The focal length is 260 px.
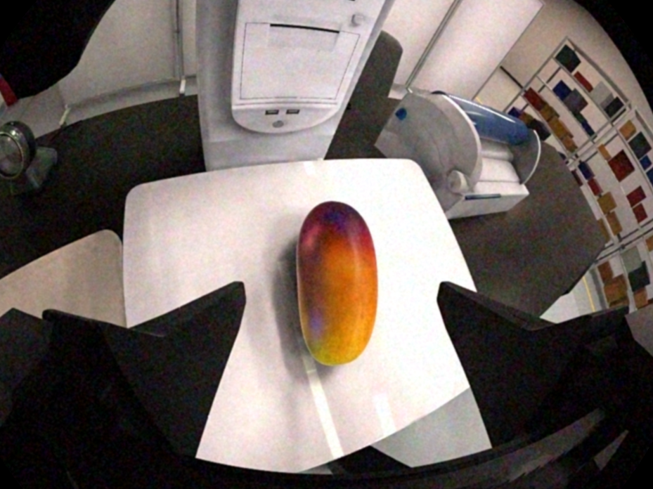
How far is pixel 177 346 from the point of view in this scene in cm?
5.9

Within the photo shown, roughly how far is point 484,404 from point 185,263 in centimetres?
22.7

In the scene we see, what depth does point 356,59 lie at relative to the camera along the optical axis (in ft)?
0.76

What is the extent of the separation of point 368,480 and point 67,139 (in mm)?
638

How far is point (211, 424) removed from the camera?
15.5 cm

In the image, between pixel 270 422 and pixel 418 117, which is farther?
pixel 418 117

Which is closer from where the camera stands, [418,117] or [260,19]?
[260,19]

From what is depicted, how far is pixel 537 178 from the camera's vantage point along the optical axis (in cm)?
71.8

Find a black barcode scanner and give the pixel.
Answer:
[37,169]

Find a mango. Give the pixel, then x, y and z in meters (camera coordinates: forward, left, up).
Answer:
(324, 272), at (0.179, 0.001, -0.019)

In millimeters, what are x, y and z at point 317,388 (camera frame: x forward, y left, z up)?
(190, 7, -117)

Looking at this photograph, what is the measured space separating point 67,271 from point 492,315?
0.43 metres

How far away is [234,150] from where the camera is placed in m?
0.33

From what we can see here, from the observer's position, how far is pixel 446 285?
10.2 cm

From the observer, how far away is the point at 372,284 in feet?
0.59

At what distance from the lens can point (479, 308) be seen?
0.08m

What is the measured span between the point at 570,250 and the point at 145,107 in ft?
3.98

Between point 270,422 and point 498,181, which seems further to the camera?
point 498,181

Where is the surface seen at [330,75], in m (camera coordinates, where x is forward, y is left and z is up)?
(0.244, -0.005, 0.183)
